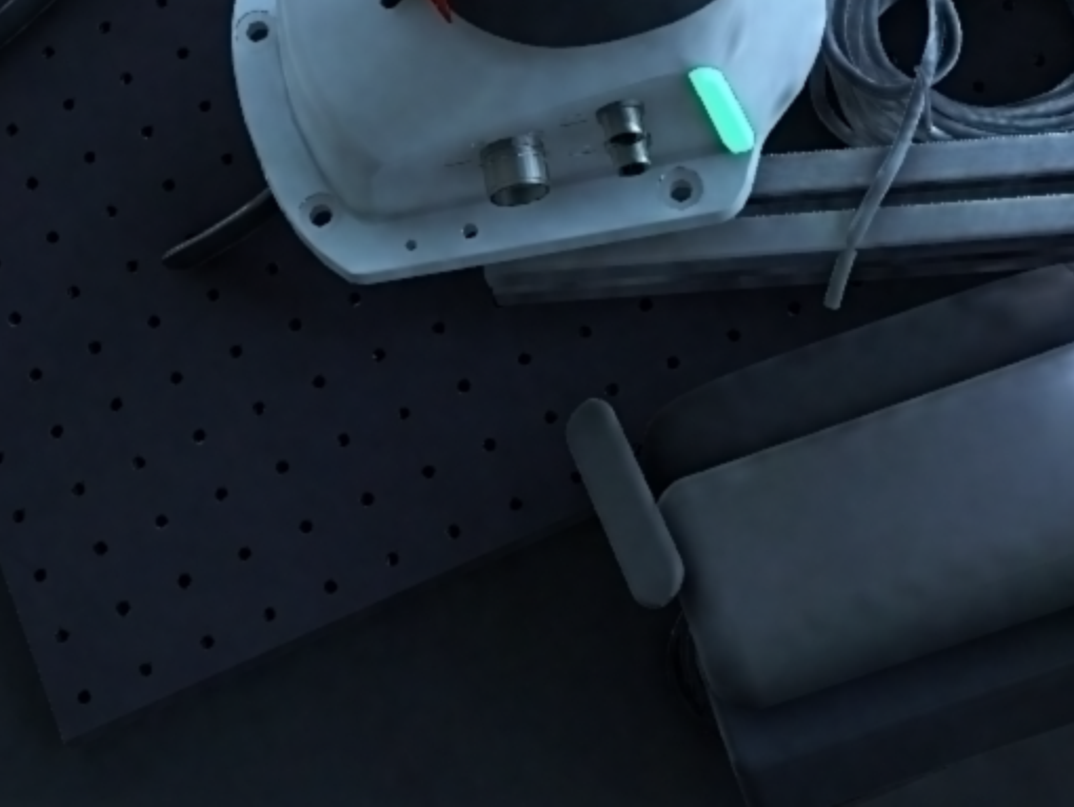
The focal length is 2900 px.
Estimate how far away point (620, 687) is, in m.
1.075
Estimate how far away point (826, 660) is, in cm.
97.3
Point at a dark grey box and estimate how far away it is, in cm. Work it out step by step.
Pixel: (862, 612)
Edges: (833, 337), (957, 762)
Size in the image = sqrt((957 - 833)^2 + (762 - 337)^2) = 443 px
Actual size: about 15.3 cm
Depth = focal length * actual size / size in the image = 2900 * 15.3 / 443 = 100.2 cm
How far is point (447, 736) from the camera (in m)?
1.078
